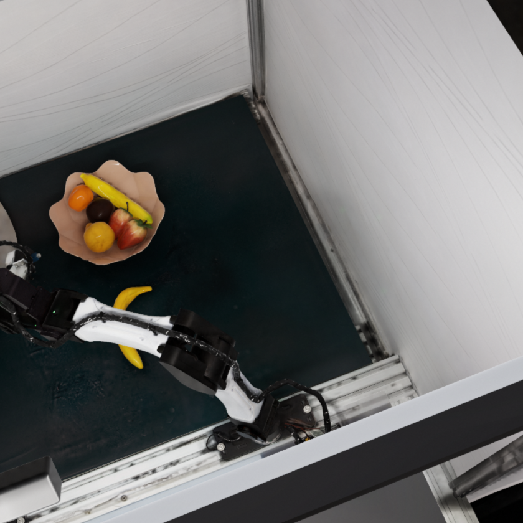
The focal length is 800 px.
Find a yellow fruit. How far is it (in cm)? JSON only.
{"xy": [106, 191], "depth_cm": 176.4}
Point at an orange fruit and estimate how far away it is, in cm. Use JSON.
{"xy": [82, 198], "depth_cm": 173.6}
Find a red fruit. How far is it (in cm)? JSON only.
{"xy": [124, 241], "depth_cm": 170.9}
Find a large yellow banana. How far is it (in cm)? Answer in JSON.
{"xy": [124, 300], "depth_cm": 169.8}
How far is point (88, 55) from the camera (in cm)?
162.7
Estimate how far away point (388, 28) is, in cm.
106.8
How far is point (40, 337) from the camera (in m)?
1.705
